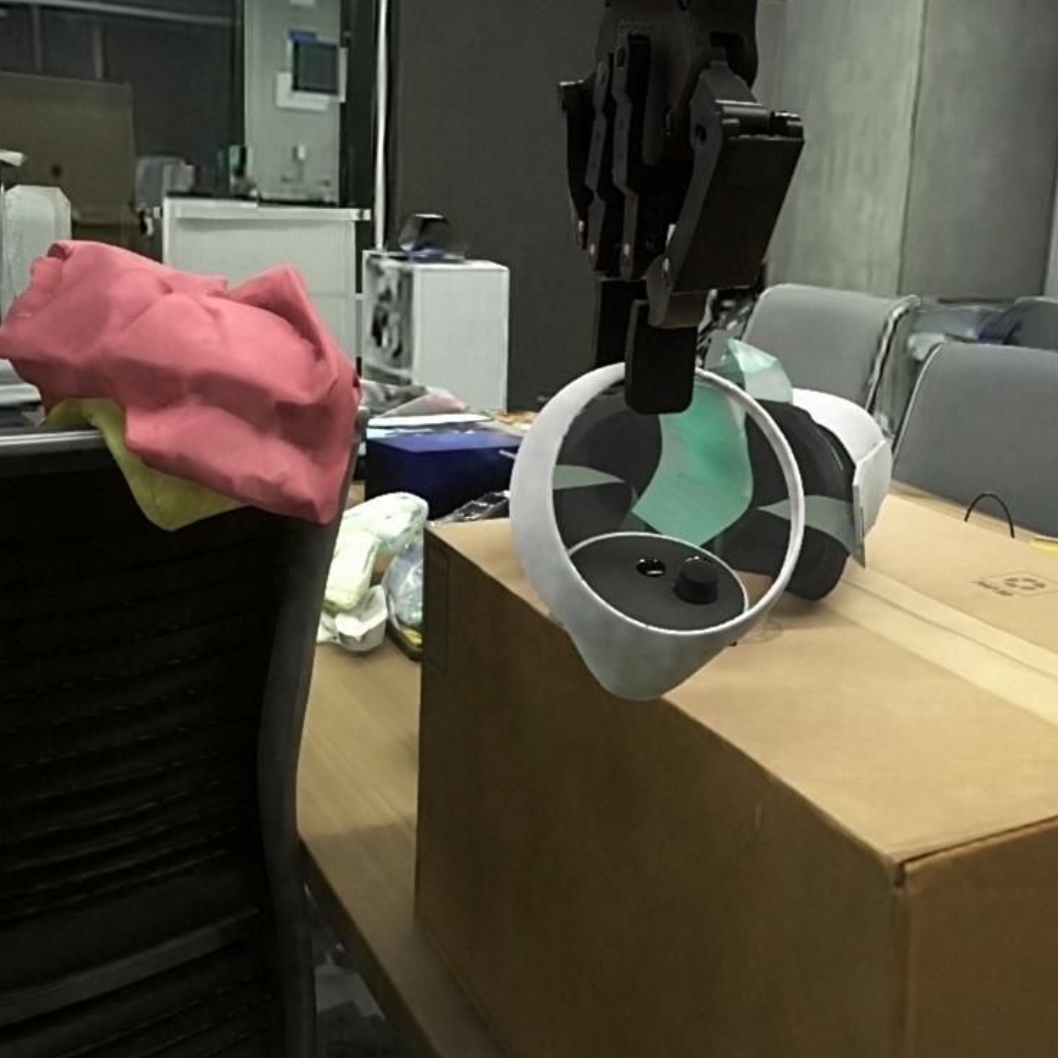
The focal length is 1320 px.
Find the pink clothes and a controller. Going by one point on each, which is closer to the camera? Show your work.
Pink clothes: at (267, 413), depth ≈ 65.7 cm
Controller: at (645, 647), depth ≈ 41.1 cm
Compare the depths: 41.1 < 65.7
Closer to the camera: controller
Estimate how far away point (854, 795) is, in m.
0.475
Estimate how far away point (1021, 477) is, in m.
2.116
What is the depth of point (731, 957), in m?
0.520
